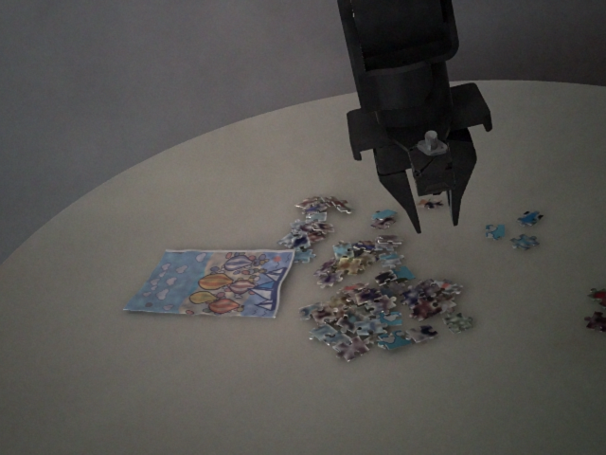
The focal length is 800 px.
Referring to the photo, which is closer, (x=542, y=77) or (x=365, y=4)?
(x=365, y=4)

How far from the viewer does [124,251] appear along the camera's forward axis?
76.8 centimetres

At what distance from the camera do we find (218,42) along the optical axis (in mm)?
1149

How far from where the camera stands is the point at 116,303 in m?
0.69

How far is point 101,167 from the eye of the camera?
1.17 m

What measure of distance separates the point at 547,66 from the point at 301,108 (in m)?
0.57

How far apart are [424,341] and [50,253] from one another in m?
0.40

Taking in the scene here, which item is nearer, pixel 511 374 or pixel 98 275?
pixel 511 374

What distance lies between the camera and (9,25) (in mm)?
1042

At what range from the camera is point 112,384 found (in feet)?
1.97

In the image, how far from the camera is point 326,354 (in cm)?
59.1

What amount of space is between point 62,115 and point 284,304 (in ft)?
1.99

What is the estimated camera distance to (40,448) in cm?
55.4

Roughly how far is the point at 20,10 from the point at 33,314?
51.0 centimetres

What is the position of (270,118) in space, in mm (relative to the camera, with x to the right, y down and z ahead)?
(-41, -134, 991)

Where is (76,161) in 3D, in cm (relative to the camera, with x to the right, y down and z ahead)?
(-32.8, -9.5, 115.2)

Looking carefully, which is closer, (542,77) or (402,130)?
(402,130)
